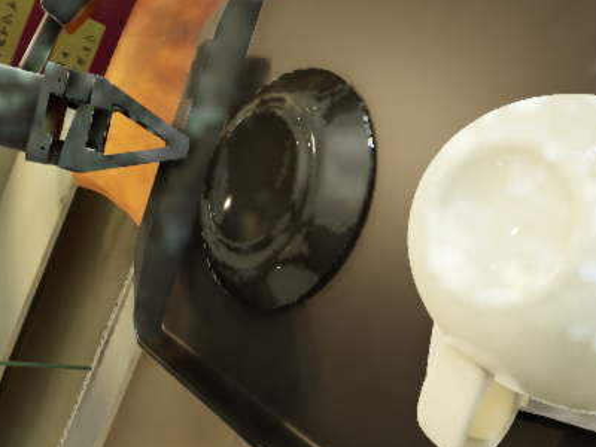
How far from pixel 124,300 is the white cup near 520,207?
1132 mm.
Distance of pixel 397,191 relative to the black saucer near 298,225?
56 mm.
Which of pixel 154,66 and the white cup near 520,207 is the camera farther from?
Pixel 154,66.
